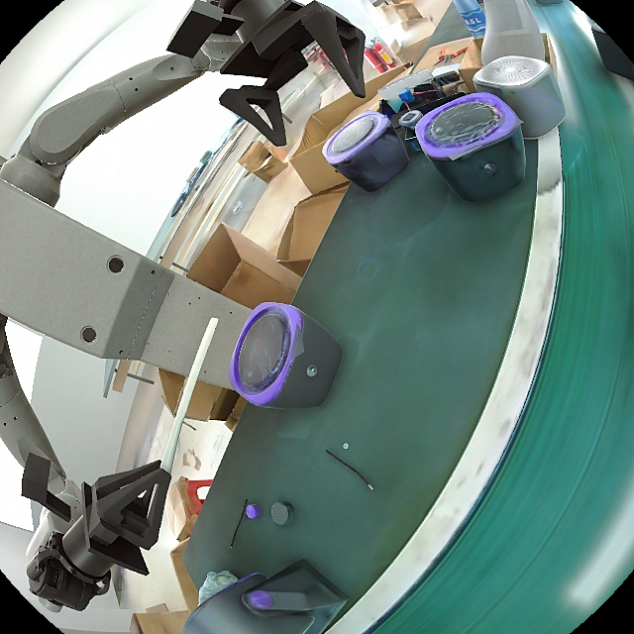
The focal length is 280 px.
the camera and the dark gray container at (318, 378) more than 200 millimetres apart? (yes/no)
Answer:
Yes
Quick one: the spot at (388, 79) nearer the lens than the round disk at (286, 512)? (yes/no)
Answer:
No
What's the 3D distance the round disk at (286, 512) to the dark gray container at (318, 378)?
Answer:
Approximately 215 millimetres
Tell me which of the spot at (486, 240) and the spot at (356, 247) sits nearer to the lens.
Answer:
The spot at (486, 240)
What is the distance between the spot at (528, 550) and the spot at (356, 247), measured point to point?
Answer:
Approximately 512 millimetres
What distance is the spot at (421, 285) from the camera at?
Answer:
Approximately 364 millimetres
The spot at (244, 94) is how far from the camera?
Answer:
Approximately 199 millimetres
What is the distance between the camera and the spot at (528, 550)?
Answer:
Approximately 151 millimetres
